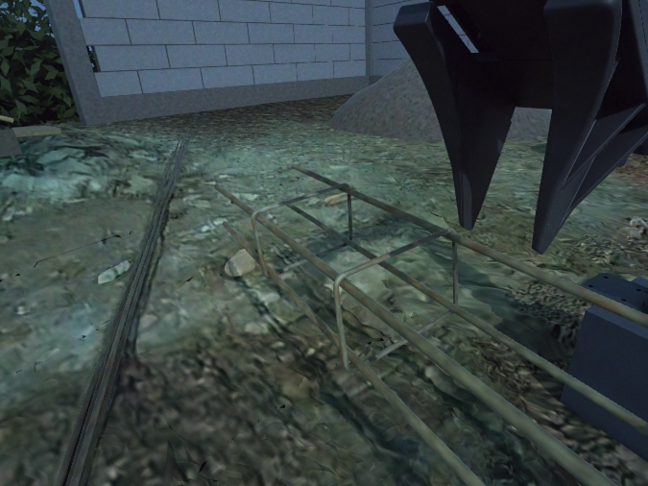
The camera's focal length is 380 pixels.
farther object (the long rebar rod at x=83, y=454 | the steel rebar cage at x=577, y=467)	The long rebar rod
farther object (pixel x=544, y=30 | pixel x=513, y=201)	Pixel x=513, y=201
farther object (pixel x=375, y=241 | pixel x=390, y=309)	Pixel x=375, y=241
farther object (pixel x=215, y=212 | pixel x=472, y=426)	Pixel x=215, y=212
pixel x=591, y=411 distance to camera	50 cm
